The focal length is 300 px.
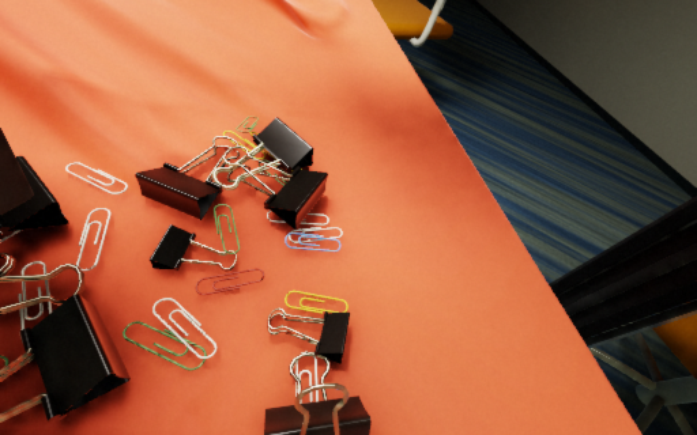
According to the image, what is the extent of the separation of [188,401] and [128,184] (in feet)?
0.348

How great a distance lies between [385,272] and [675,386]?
1056mm

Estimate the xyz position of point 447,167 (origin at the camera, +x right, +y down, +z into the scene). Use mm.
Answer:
(69, -35, 207)

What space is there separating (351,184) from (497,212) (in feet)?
0.311

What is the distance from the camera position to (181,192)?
133mm

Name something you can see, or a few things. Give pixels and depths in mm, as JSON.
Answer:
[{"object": "small black binder clip", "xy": [172, 257], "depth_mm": 123}]

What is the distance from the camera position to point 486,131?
5.657ft

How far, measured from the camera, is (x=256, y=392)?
105mm

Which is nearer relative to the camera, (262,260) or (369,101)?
(262,260)

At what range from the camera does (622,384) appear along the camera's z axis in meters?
0.939

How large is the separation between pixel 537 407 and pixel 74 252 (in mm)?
199

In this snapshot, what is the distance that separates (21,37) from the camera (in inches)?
6.63

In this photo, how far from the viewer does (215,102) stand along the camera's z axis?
0.199 metres

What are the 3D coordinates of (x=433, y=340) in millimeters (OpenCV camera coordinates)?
(37, 54, 130)

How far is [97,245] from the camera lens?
0.125 meters

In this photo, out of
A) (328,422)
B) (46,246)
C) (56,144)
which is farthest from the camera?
(56,144)

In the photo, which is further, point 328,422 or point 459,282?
point 459,282

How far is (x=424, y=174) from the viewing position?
197 millimetres
